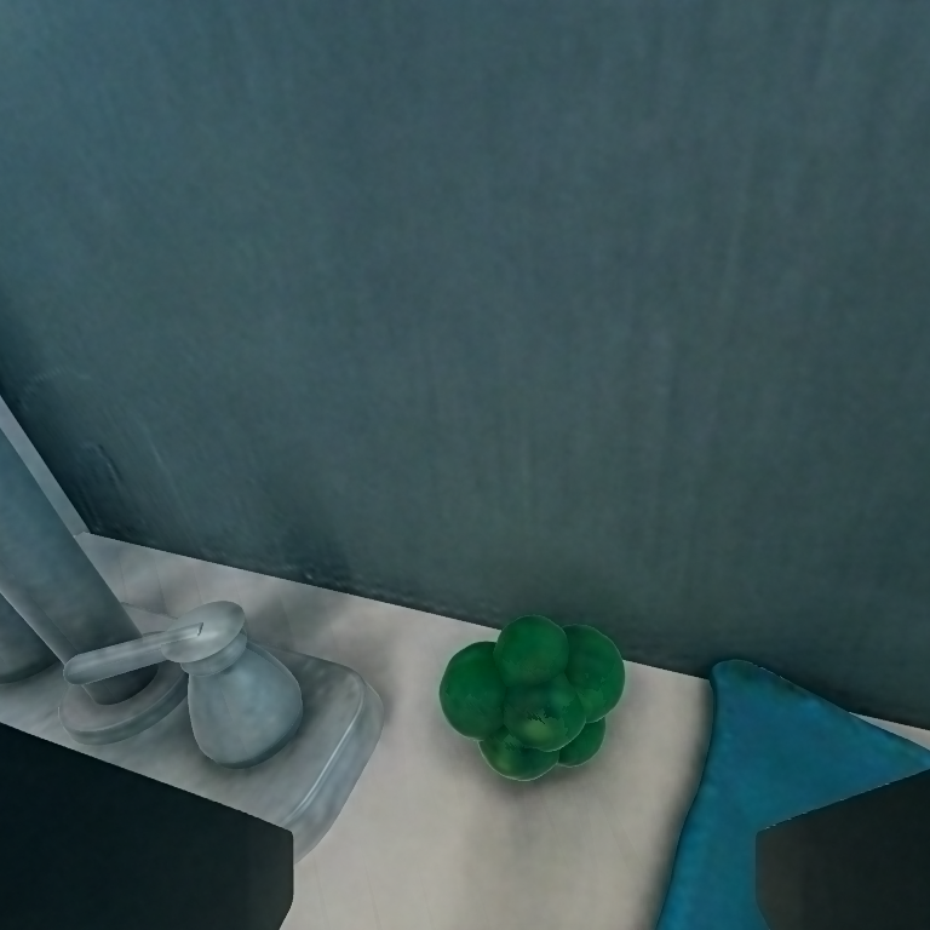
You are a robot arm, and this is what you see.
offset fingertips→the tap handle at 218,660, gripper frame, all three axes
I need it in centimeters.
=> 7.7cm left, 1.5cm up and 4.6cm forward
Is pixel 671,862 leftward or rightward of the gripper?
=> right
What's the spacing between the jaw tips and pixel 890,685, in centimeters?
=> 13.6cm
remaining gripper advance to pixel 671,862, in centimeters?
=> 5.0cm
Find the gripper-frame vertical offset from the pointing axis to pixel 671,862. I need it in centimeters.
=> 3.9cm down
